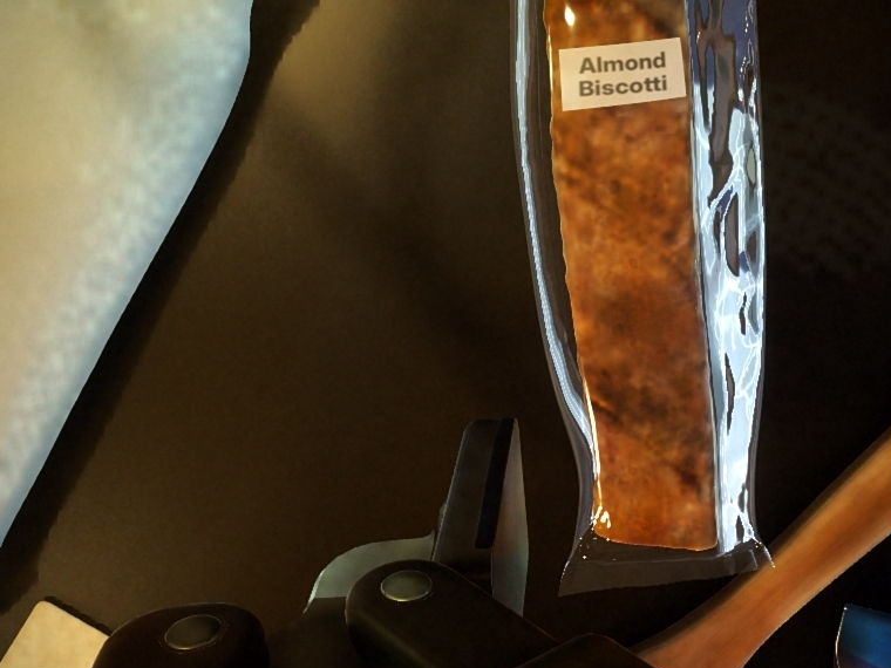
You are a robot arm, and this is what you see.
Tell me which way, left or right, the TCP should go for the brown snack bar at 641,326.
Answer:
Left.
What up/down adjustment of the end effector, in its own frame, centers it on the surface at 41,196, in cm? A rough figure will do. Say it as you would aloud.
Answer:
Up two centimetres.
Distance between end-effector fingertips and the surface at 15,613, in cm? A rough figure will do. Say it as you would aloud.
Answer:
Nineteen centimetres.
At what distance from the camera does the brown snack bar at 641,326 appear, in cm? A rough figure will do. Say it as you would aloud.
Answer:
Twenty-two centimetres.
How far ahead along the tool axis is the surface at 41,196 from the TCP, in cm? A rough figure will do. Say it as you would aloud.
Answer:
Four centimetres.
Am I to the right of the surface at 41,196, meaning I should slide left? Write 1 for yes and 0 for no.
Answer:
1
